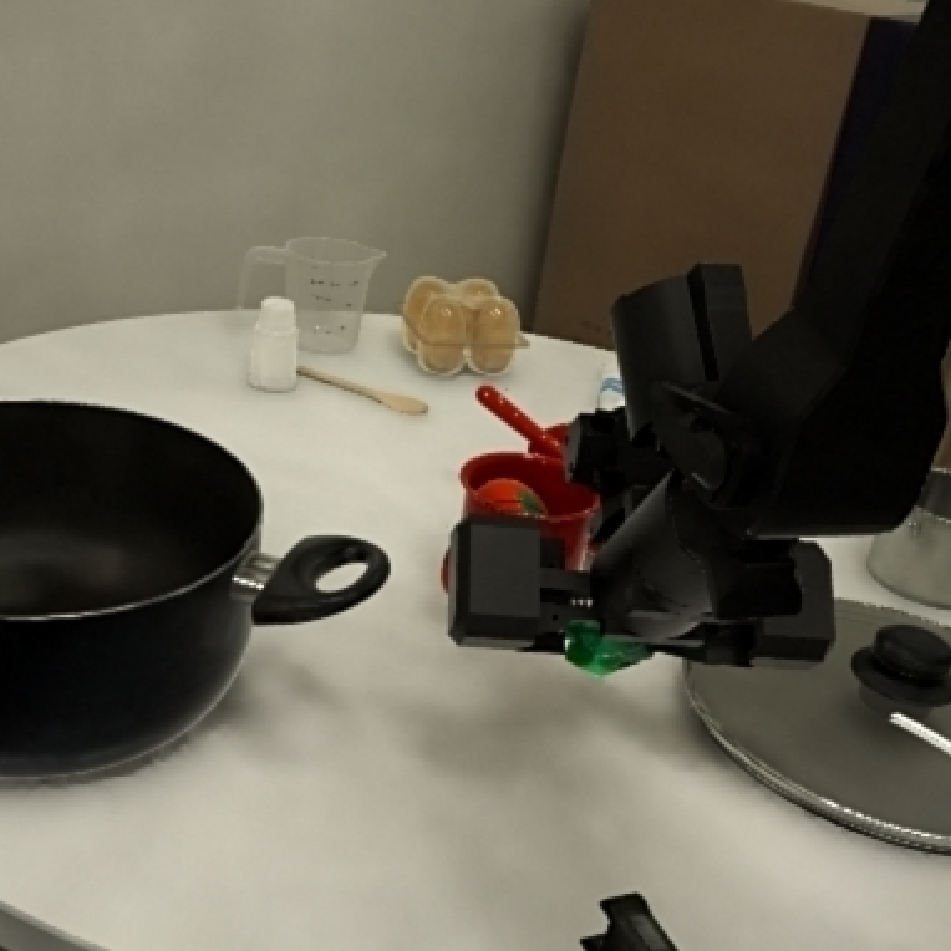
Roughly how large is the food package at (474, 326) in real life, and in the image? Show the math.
Actual size ≈ 11.1 cm
Opposite edges: (401, 326), (520, 326)
Apparent size = 520 - 401 = 119 px
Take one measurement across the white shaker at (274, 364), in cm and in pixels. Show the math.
Actual size ≈ 5.6 cm
Opposite edges: (271, 392), (280, 326)
Apparent size = √((280 - 271)² + (392 - 326)²) = 67 px
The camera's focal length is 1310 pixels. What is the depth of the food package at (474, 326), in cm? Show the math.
Distance from the camera = focal length × actual size / apparent size = 1310 × 11.1 / 119 = 122.2 cm
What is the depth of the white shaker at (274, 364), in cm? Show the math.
Distance from the camera = focal length × actual size / apparent size = 1310 × 5.6 / 67 = 109.5 cm
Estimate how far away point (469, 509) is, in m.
0.80
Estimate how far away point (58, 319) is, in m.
1.36
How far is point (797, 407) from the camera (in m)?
0.43
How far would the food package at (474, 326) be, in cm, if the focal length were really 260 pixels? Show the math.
Distance from the camera = focal length × actual size / apparent size = 260 × 11.1 / 119 = 24.3 cm
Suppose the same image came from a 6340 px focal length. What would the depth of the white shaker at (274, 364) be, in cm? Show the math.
Distance from the camera = focal length × actual size / apparent size = 6340 × 5.6 / 67 = 529.9 cm
